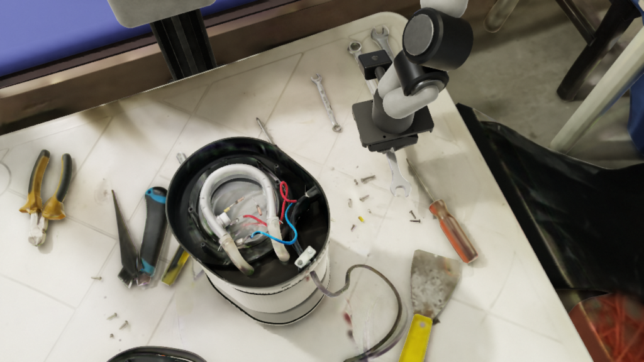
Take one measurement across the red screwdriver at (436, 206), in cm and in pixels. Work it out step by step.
Real size ~ 19.0 cm
Edges: (406, 159), (472, 260)
Apparent size = sqrt((472 - 406)**2 + (260 - 159)**2) = 121 px
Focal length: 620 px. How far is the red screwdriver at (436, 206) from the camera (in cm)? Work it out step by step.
Depth = focal length * real size / apparent size = 620 * 19.0 / 121 = 97.4 cm
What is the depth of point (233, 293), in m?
0.771
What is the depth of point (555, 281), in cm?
154.0
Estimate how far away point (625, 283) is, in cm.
152.9
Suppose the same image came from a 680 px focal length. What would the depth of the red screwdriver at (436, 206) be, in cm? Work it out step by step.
Depth = focal length * real size / apparent size = 680 * 19.0 / 121 = 106.8 cm
